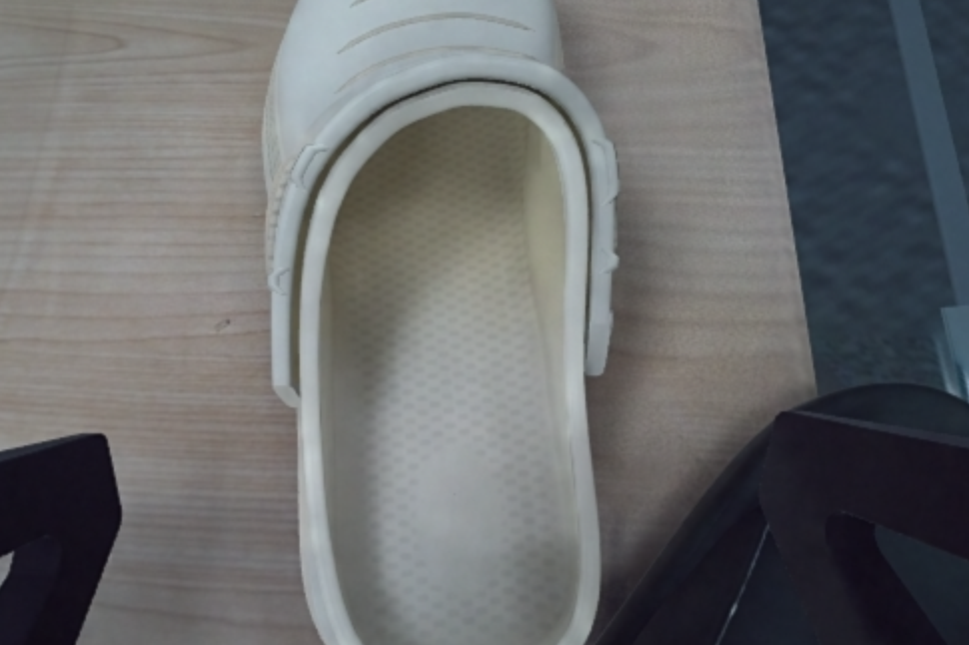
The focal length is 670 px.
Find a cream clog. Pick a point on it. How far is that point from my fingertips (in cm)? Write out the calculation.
Where the fingertips would meet: pixel (439, 465), depth: about 9.1 cm
Cream clog: pixel (472, 246), depth: about 22.0 cm
Ahead = object depth - fingertip depth = 22.0 - 9.1 = 12.9 cm
Right of the fingertips: about 1.3 cm
Down from the fingertips: about -4.8 cm
Total distance = sqrt(ahead^2 + right^2 + down^2) = sqrt(12.9^2 + 1.3^2 + (-4.8)^2) = 13.8 cm
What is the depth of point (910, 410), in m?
0.206
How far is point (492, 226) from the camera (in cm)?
22.2
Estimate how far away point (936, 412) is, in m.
0.206
